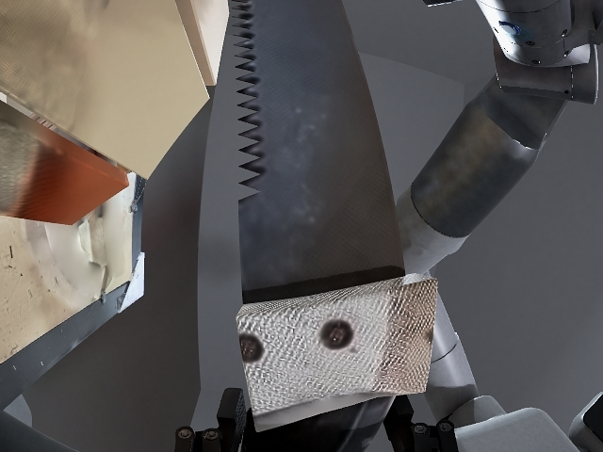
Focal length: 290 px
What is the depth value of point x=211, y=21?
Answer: 103 millimeters.
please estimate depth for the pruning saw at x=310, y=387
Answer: 89 millimeters.
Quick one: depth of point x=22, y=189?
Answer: 74 millimeters.
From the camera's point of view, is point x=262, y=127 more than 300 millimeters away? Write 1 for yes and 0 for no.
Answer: 0
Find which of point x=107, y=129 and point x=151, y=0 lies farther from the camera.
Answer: Point x=107, y=129.
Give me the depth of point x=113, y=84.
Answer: 73 millimeters.
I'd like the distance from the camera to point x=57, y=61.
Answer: 47 millimeters.
